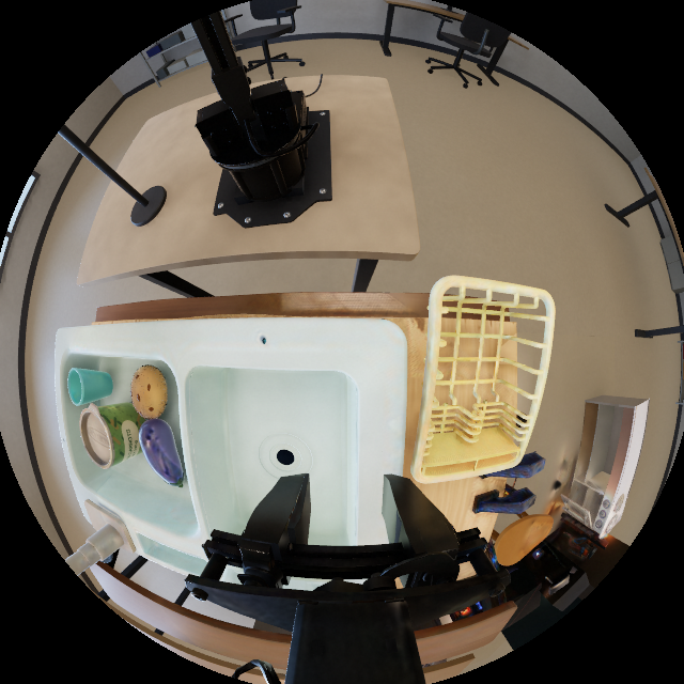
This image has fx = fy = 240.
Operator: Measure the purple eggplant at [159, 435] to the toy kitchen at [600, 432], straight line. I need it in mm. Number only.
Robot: 1999
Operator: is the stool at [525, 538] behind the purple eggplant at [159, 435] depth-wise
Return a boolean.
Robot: true
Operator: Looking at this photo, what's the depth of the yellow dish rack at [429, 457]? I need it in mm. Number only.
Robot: 190
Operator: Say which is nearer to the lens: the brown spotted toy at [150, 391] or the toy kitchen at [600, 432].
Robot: brown spotted toy
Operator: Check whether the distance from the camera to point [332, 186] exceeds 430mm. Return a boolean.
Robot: false
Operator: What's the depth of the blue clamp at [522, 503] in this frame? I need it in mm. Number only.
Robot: 180
